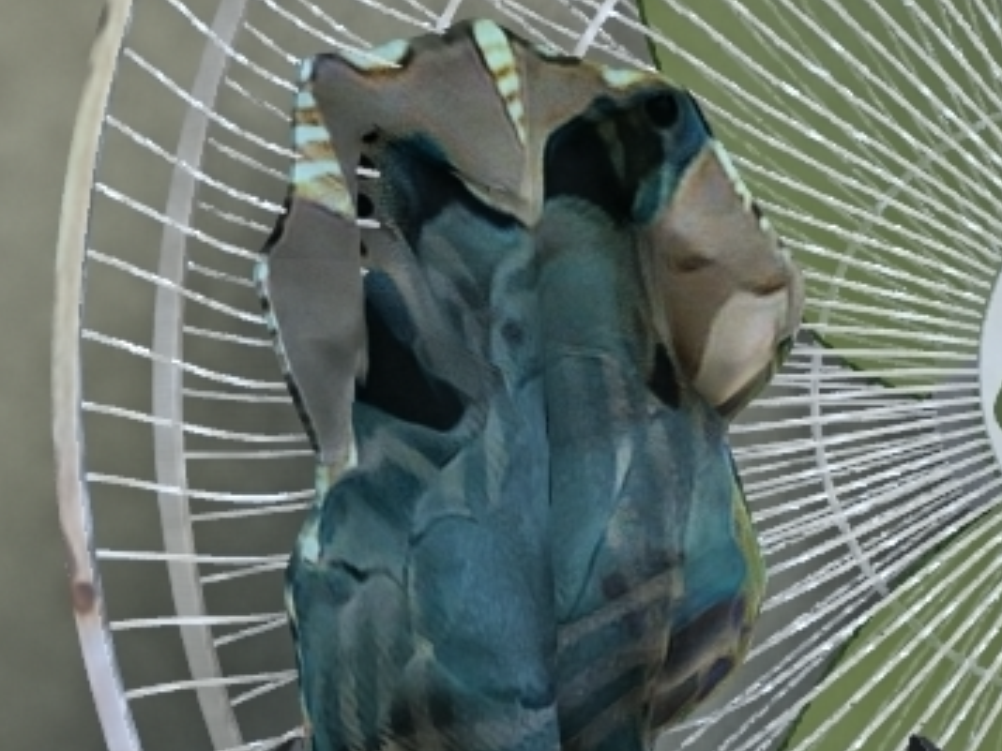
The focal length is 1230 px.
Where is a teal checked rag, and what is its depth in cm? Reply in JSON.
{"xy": [454, 608], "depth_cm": 22.4}
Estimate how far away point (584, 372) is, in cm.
23.8
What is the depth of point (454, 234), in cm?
24.2
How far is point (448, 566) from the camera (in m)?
0.227
